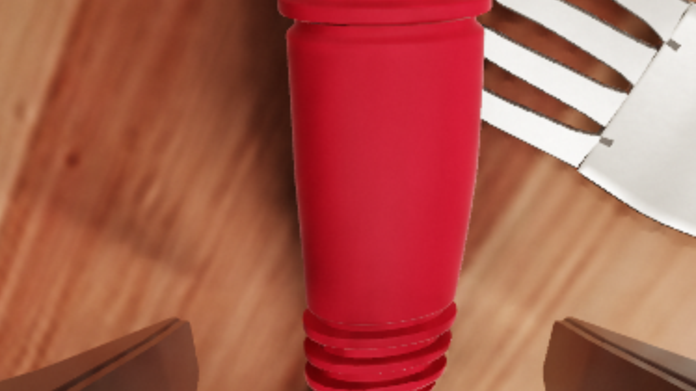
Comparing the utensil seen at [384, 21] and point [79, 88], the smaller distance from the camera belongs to the utensil seen at [384, 21].
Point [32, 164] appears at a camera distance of 13 cm.
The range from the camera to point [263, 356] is 14 cm.
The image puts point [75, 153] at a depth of 13 cm.
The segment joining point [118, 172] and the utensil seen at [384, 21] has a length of 5 cm.
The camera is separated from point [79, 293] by 14 cm.
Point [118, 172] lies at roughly 13 cm from the camera.
